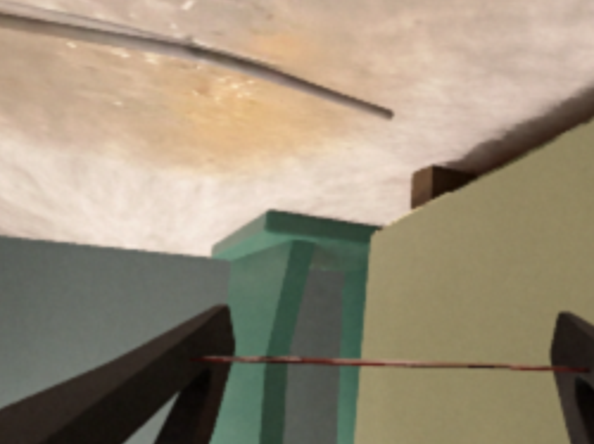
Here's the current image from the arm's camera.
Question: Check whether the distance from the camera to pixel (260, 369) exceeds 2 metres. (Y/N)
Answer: N.

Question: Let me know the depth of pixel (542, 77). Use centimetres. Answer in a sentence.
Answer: From where the picture was taken, pixel (542, 77) is about 31.1 centimetres away.

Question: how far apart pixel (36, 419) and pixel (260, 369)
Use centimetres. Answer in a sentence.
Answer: The direct distance between pixel (36, 419) and pixel (260, 369) works out to 106.3 centimetres.

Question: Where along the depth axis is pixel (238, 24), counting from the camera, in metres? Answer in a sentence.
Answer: From the viewpoint of this photo, pixel (238, 24) is 0.317 metres away.

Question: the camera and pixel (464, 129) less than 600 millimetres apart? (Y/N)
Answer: Y.

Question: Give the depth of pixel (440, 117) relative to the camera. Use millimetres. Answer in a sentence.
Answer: From where the picture was taken, pixel (440, 117) is about 409 millimetres away.

